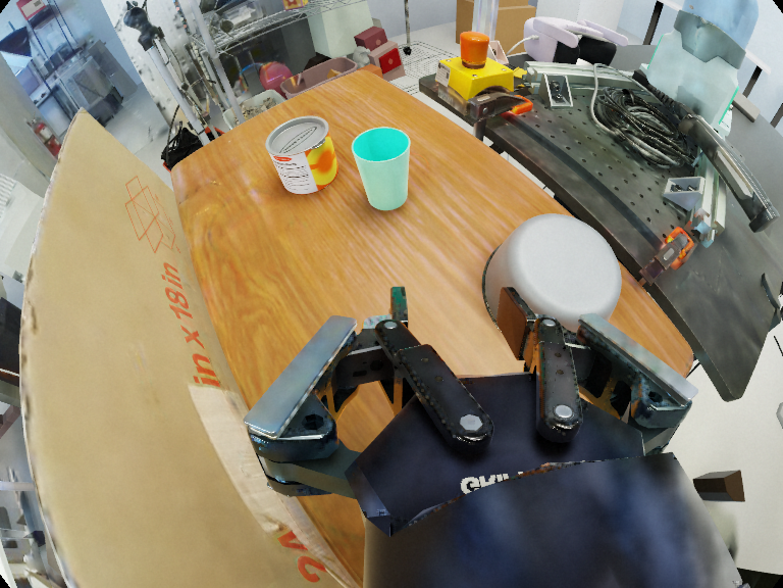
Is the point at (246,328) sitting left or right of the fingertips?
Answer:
Left.
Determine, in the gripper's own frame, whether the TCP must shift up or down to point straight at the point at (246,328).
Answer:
Down.
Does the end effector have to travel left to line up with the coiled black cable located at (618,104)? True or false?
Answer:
False.
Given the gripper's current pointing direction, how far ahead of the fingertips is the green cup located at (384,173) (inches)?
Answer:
4.7 inches.
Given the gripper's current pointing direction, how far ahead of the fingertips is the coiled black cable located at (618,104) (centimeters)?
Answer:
24.1 centimeters.
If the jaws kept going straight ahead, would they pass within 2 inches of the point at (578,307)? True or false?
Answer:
False.
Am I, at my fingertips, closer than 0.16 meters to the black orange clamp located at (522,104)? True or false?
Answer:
False.
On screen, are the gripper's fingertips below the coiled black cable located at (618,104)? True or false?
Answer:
True.
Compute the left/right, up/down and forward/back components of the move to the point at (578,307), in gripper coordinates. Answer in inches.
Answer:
3.7 inches to the right, then 0.6 inches down, then 0.8 inches forward.
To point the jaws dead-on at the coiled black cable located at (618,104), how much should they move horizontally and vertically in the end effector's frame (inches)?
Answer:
10.7 inches to the right, then 6.8 inches up.
